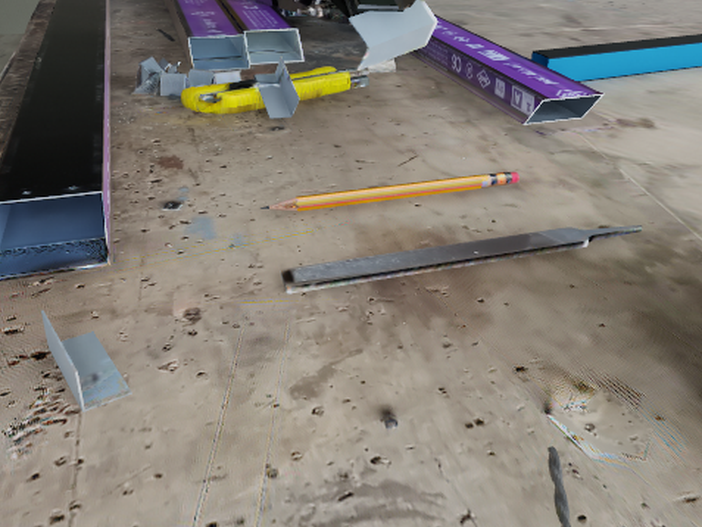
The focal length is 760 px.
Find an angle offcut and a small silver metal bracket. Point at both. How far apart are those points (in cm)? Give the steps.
Angle offcut: pixel (387, 43), depth ~ 36.6 cm
Small silver metal bracket: pixel (106, 386), depth ~ 27.8 cm
Offset in the image plane ~ 17.3 cm
Depth offset = 36.6 - 27.8 = 8.8 cm
Straight-line distance = sqrt(offset in the image plane**2 + depth offset**2) = sqrt(17.3**2 + 8.8**2) = 19.4 cm
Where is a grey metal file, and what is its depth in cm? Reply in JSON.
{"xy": [399, 267], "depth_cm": 35.9}
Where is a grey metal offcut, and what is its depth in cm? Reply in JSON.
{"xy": [270, 89], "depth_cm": 58.4}
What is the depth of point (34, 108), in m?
0.49
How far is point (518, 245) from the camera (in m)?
0.38
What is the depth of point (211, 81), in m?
0.63
